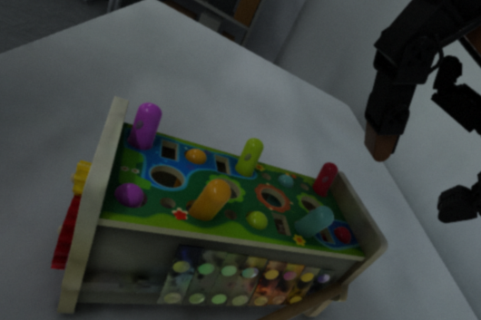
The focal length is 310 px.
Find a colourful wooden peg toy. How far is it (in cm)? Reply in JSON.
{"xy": [135, 207], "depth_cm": 20.3}
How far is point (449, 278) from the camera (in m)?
0.592
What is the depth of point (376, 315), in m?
0.409
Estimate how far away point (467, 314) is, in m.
0.529
